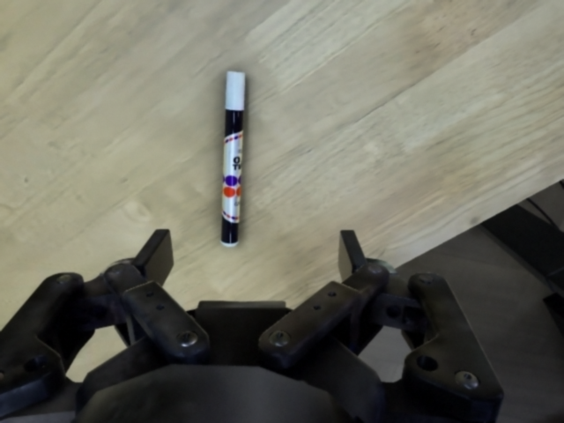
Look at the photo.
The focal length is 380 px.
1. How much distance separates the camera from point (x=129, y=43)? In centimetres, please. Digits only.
28.8
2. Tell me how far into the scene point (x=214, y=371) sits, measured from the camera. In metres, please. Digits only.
0.071
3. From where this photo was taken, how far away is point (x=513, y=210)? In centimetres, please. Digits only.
79.0
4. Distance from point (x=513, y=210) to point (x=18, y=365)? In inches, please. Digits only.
34.9
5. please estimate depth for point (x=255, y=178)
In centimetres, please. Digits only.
32.5
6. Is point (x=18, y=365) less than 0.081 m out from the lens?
no
